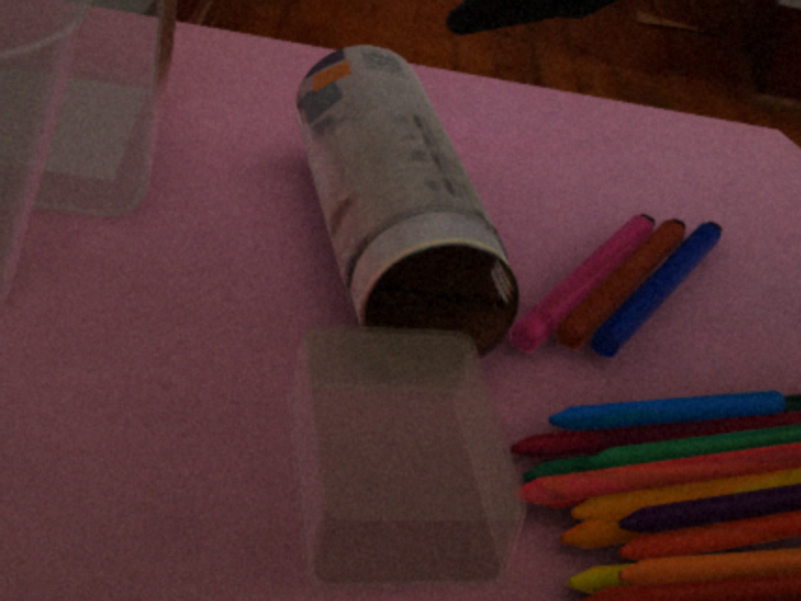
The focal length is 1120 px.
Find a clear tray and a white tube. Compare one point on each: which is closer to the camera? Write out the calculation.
Clear tray: pixel (376, 433), depth ≈ 34.7 cm
White tube: pixel (387, 185), depth ≈ 41.9 cm
Comparison: 34.7 < 41.9
Answer: clear tray
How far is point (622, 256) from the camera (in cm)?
50.8
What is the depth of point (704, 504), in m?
0.369
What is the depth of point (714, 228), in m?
0.545
